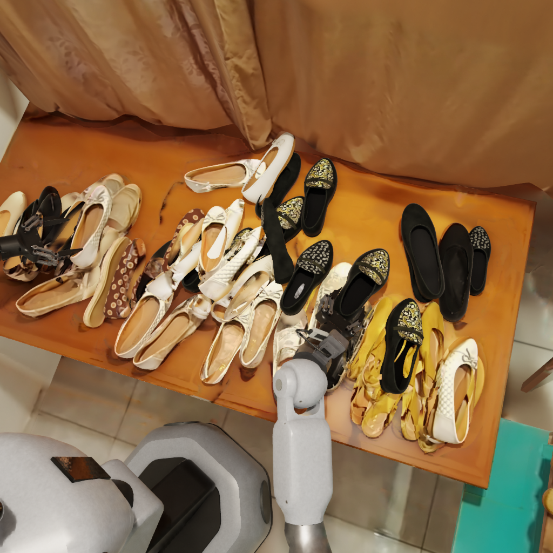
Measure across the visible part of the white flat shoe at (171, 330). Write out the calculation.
True span ~ 7.2 cm
Edge pixels: (163, 322), (182, 341)
Span in pixels = sqrt((182 - 163)**2 + (341 - 322)**2) = 27 px
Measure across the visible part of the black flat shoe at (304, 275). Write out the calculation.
True span ~ 7.2 cm
Edge pixels: (294, 268), (317, 285)
Span in pixels = sqrt((317 - 294)**2 + (285 - 268)**2) = 29 px
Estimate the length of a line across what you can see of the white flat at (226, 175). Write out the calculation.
True span ~ 19.1 cm
Edge pixels: (186, 184), (253, 170)
Span in pixels = sqrt((253 - 186)**2 + (184 - 170)**2) = 68 px
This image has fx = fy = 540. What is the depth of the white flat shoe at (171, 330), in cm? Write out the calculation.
Distance from the camera = focal length * true span / span in pixels = 540 * 7.2 / 27 = 144.0 cm
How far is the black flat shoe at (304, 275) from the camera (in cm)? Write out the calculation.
Distance from the camera = focal length * true span / span in pixels = 540 * 7.2 / 29 = 134.1 cm
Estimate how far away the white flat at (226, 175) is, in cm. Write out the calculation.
Distance from the camera = focal length * true span / span in pixels = 540 * 19.1 / 68 = 151.7 cm
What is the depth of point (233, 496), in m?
1.720
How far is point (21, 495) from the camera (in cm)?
86.0
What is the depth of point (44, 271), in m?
1.510
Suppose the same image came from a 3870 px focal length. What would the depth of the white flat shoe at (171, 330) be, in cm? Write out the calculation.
Distance from the camera = focal length * true span / span in pixels = 3870 * 7.2 / 27 = 1032.0 cm
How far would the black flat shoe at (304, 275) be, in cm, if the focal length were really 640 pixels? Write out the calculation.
Distance from the camera = focal length * true span / span in pixels = 640 * 7.2 / 29 = 158.9 cm
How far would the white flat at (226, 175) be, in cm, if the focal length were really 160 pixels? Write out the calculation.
Distance from the camera = focal length * true span / span in pixels = 160 * 19.1 / 68 = 44.9 cm
